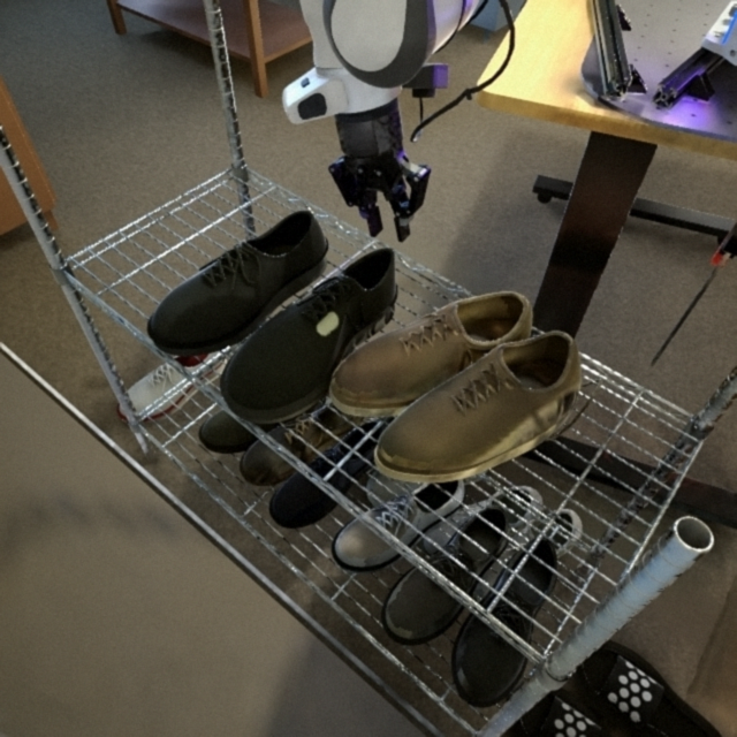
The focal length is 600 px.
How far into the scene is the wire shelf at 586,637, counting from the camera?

48.9 centimetres.

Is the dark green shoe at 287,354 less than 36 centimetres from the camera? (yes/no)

No.

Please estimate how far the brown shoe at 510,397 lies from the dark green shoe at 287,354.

28.0 centimetres.

